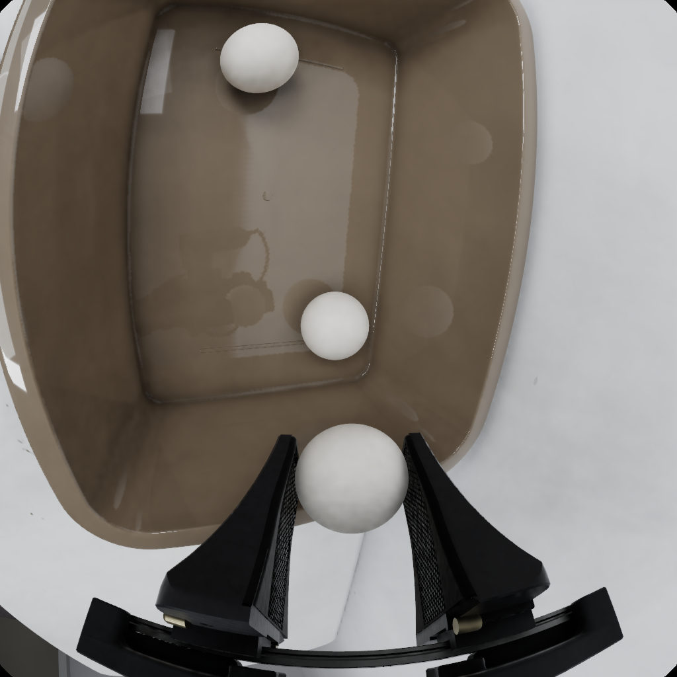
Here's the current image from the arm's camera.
Input: How far apart, point to point, are the point at (15,428) and the point at (478,107), in centimetres? Leave out the unit.
Output: 35.6
Input: How far apart, point to point, are the point at (248,139) and the point at (201,188), in centimetres? Leave out the unit.
Output: 3.8
Input: How far apart, point to point, are the point at (397,232) and the point at (124,439), in centimetres? Leave out the unit.
Output: 20.2
Input: For this image, determine the depth of the point at (116,175). Measure in centimetres. Leave out the unit.
Output: 11.9
Input: Depth estimate for the point at (478,107), please. Measure in centimetres. Leave out the unit.
Output: 13.3
Input: From the camera's point of view, is the point at (397,232) more than 40 cm away? Yes or no?
Output: No
Input: Looking at this photo, what's the depth of the point at (248,139), in centimetres? Leave out the unit.
Output: 15.1
Input: Guess how far the point at (15,428) is from the lens. Measure in centimetres. Leave out the unit.
Output: 14.0
